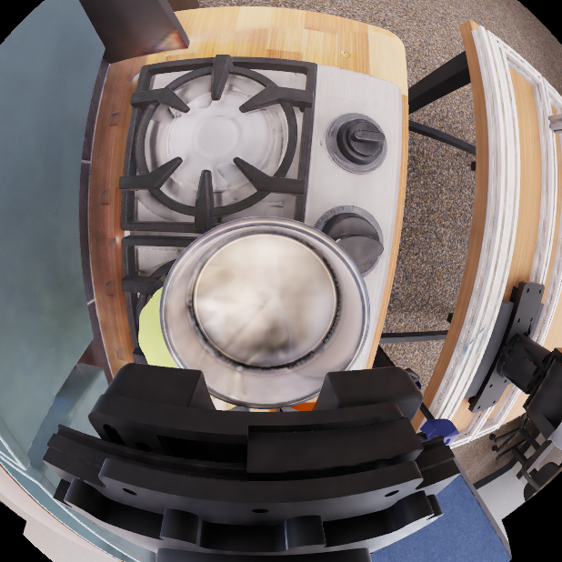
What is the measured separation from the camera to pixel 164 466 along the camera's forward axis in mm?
32

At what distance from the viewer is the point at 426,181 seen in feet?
2.27

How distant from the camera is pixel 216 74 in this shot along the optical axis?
0.12 metres

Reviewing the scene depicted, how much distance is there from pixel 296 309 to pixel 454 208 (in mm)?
885

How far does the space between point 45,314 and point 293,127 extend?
19.0cm

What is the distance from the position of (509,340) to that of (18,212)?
45.5 cm

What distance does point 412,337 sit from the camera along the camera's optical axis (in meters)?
0.67

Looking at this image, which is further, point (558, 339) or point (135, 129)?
point (558, 339)

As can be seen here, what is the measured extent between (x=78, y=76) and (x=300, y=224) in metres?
0.17

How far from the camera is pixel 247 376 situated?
0.459 ft

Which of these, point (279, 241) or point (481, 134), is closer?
point (279, 241)

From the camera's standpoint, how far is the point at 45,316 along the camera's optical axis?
94 millimetres

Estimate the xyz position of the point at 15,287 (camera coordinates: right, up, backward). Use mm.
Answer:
(-123, -4, -69)

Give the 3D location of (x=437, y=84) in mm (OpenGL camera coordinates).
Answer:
(258, 322, -264)

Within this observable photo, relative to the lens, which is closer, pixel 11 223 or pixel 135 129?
pixel 11 223

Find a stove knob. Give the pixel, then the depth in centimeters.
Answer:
(367, 136), 14.1 centimeters

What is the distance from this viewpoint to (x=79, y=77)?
0.08 meters

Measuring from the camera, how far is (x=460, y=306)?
0.24 m
